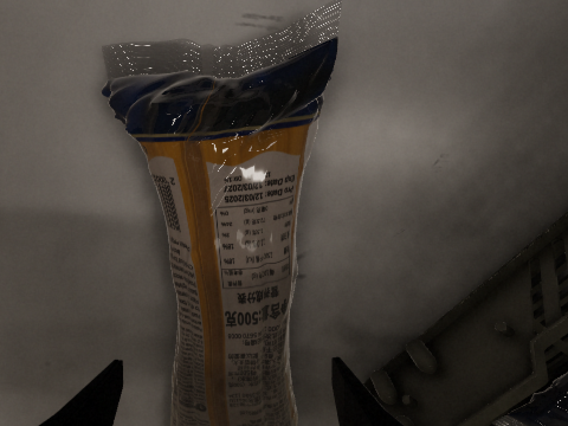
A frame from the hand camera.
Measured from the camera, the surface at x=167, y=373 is 168 mm away.
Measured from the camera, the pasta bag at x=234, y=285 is 106 mm away.
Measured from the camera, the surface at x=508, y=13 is 123 mm away.
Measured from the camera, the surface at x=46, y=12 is 97 mm away.
